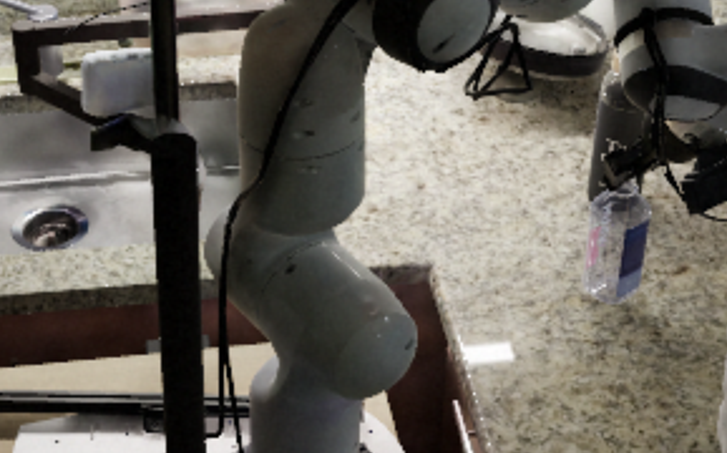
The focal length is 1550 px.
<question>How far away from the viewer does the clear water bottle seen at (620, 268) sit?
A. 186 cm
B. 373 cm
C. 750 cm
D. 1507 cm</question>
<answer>A. 186 cm</answer>
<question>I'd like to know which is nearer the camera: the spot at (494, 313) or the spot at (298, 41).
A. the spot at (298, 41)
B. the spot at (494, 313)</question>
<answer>A. the spot at (298, 41)</answer>
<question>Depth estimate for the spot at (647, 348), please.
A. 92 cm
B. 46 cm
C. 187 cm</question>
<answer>C. 187 cm</answer>
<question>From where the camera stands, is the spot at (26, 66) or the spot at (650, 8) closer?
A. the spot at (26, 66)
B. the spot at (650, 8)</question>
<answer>B. the spot at (650, 8)</answer>
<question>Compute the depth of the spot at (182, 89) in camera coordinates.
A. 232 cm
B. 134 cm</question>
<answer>A. 232 cm</answer>
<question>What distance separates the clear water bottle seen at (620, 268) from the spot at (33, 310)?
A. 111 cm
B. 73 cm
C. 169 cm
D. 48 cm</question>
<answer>B. 73 cm</answer>
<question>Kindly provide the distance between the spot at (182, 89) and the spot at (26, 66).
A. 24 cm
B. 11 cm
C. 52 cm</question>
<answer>C. 52 cm</answer>
